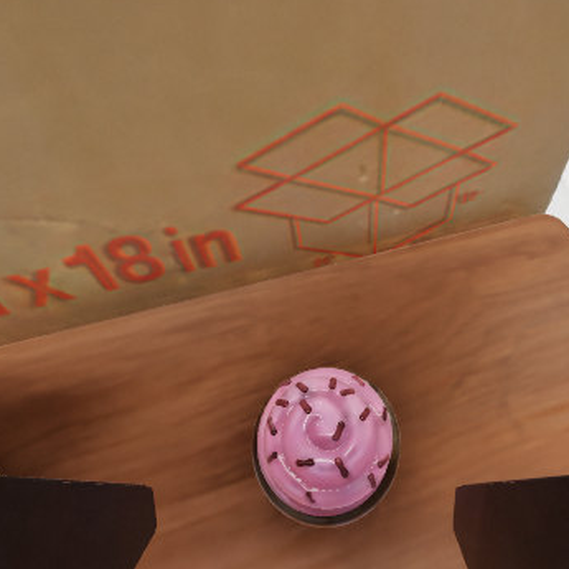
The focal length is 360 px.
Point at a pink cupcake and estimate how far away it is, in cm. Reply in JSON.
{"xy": [324, 446], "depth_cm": 10.1}
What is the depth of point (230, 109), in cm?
15.5
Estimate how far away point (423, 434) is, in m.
0.149
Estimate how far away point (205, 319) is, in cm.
17.7
